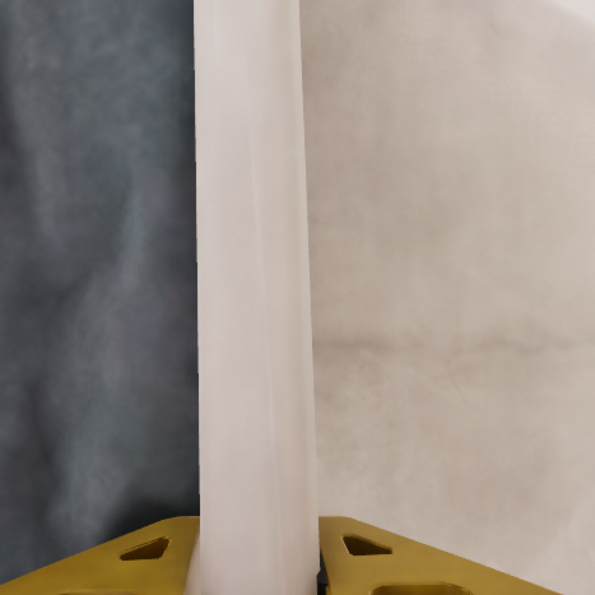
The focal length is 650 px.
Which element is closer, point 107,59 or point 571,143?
point 107,59

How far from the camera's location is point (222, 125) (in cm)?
7.6

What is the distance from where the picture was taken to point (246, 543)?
0.066 meters

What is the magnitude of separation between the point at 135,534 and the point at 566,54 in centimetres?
18.0

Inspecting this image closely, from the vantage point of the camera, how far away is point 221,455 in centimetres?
6.9

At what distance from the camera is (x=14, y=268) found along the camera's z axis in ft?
0.360

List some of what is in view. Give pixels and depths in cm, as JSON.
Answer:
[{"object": "white plastic basket", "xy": [254, 277], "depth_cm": 7.2}]

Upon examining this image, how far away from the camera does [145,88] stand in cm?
9.9

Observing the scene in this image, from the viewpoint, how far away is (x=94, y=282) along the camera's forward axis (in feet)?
0.350

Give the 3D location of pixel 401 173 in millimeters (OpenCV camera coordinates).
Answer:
(32, -38, 205)

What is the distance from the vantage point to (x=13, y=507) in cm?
10.4

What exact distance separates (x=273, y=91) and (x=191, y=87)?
0.087 feet

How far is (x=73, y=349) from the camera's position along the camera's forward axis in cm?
10.7

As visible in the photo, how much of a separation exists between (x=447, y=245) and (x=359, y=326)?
3.7cm

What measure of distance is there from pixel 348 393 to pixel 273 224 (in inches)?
5.57

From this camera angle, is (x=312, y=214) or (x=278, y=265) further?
(x=312, y=214)

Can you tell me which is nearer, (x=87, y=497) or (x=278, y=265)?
(x=278, y=265)

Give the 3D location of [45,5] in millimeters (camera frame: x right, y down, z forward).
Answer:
(-40, -46, 105)
